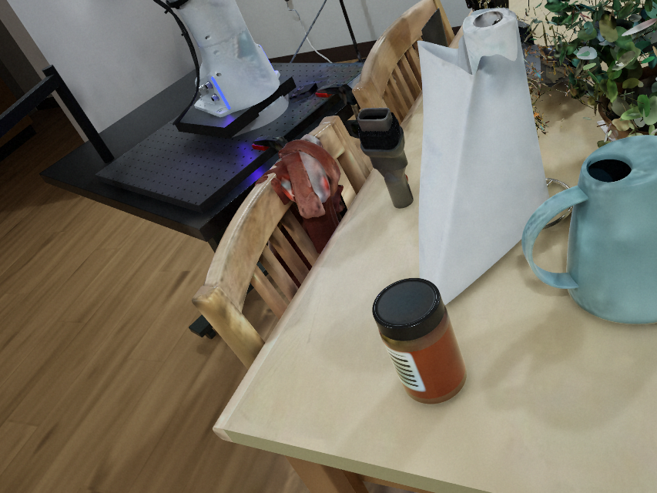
> Find the distance between the grey gadget at 380,135 and the dining chair at 219,304.
about 0.336 meters
> Check whether the red jar at 436,369 lies at a greater depth than the spot at 503,289.
no
> Find the depth of the grey gadget at 380,135.
about 0.867 meters
> Measure how far the white paper bag at 484,125 and the spot at 503,289 are from each other.
about 0.205 meters
> Please report the distance between the lens and the teal watering can at 611,275.
about 0.606 meters
> Between the red jar at 436,369 and the spot at 420,413, how far is it?
about 0.067 meters
